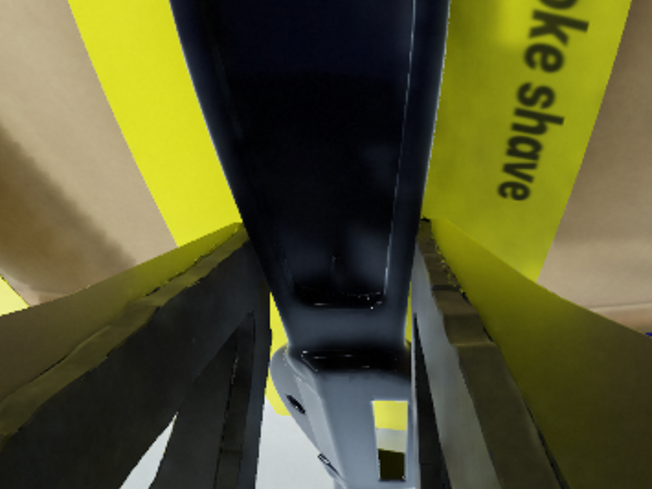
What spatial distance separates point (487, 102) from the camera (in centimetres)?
7.5

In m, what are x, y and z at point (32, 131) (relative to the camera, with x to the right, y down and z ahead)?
(-0.070, -0.023, 0.118)

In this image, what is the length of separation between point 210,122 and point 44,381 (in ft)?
0.111

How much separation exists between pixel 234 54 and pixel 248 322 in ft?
0.113

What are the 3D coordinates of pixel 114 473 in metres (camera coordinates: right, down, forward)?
(-0.015, 0.016, 0.035)

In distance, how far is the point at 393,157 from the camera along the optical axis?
2.36 inches

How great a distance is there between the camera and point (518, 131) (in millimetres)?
78

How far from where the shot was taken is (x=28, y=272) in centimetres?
21.4

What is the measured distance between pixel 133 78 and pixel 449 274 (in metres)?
0.057

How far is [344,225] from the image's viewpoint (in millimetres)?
70

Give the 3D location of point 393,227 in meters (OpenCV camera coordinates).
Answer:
(0.008, -0.002, 0.065)

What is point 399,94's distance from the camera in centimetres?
5.4

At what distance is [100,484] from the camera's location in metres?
0.033

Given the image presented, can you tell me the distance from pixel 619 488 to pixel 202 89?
0.160 ft

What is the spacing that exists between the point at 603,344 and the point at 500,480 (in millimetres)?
14

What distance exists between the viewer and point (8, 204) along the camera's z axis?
156mm

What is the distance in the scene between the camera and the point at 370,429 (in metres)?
0.099

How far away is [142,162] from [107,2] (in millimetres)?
33
